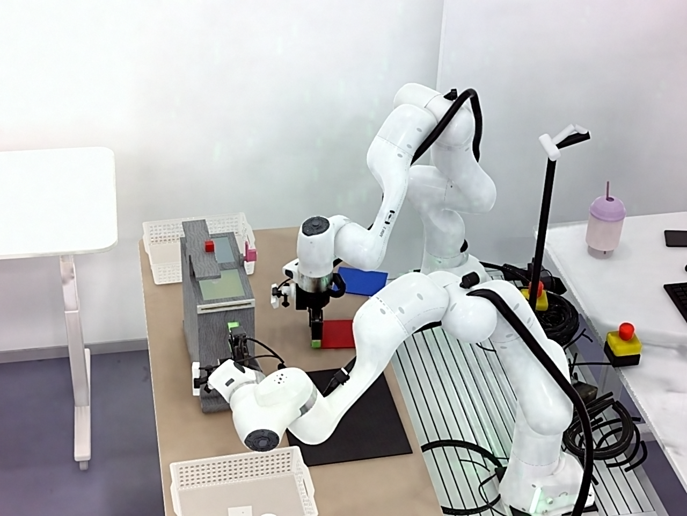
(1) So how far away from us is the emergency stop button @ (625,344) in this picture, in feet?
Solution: 10.6
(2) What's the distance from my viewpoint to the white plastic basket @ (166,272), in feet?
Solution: 11.0
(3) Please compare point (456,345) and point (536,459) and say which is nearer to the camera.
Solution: point (536,459)
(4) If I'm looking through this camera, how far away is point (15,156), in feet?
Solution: 12.7
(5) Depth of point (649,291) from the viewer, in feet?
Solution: 11.6
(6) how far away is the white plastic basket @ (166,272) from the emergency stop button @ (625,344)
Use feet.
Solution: 4.0
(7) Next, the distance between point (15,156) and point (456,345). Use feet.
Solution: 4.9
